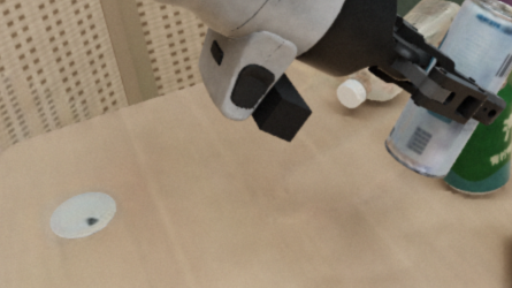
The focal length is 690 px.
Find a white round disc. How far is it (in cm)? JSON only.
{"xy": [88, 217], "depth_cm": 72.5}
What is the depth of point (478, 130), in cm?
61.2
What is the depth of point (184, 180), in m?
0.755
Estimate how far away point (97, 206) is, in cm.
73.7
